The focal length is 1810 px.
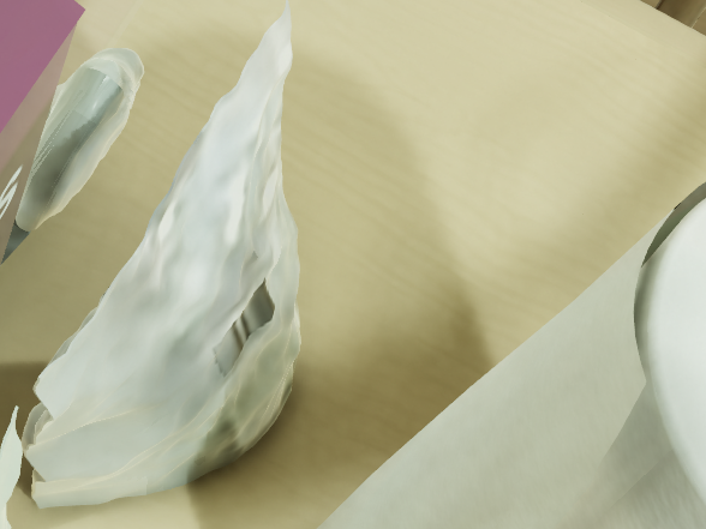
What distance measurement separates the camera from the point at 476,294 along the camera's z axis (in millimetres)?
789

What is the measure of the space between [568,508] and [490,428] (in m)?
0.047

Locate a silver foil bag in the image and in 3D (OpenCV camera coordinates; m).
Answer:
[169,422], at (-0.064, 0.055, 0.631)

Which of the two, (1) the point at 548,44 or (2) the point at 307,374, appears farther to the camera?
(1) the point at 548,44

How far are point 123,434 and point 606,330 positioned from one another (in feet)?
0.756

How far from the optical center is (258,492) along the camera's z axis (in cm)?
70.4

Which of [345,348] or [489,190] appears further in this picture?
[489,190]

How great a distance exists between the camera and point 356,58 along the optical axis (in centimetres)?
83.7

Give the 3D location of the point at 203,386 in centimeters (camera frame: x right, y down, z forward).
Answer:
(-5.2, 4.3, 63.1)

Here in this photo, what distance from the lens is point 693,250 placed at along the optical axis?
447 millimetres

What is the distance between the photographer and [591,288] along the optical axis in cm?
48.8

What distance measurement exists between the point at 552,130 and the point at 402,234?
0.108 meters

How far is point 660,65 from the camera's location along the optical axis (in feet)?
2.955

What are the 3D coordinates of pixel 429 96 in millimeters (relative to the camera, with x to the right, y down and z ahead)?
(35, -78, 840)

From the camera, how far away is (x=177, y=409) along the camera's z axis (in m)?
0.627

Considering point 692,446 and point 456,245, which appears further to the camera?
point 456,245

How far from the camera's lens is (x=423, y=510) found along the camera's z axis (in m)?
0.535

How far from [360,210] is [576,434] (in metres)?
0.347
